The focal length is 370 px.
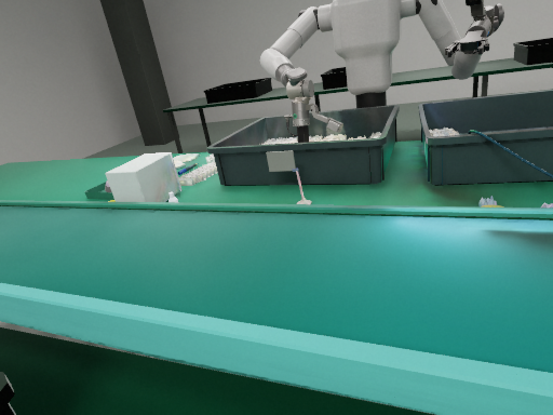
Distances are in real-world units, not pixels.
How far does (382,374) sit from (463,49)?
38.80 inches

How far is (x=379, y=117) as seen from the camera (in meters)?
1.521

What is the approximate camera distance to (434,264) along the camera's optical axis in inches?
25.91

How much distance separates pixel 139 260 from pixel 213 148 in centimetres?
56.9

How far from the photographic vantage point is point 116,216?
113.7 centimetres

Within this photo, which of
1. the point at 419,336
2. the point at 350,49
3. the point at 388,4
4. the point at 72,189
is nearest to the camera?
the point at 419,336

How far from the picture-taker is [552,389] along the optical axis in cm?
39.4

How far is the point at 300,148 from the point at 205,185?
44.8 centimetres

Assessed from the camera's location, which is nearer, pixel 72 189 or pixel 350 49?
pixel 350 49

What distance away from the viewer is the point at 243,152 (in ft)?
4.186

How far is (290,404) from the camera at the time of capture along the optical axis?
0.499 m

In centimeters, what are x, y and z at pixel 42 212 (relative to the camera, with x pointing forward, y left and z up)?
(129.4, 82.6, -1.7)

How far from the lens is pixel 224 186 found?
137.9 cm

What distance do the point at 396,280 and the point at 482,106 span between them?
3.455 ft

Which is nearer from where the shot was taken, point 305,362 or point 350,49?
point 305,362

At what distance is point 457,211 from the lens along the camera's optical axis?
791 millimetres

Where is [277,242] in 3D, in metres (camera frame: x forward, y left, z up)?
(0.823, -0.001, -0.079)

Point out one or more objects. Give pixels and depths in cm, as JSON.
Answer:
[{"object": "card stand", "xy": [284, 158], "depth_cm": 106.5}]
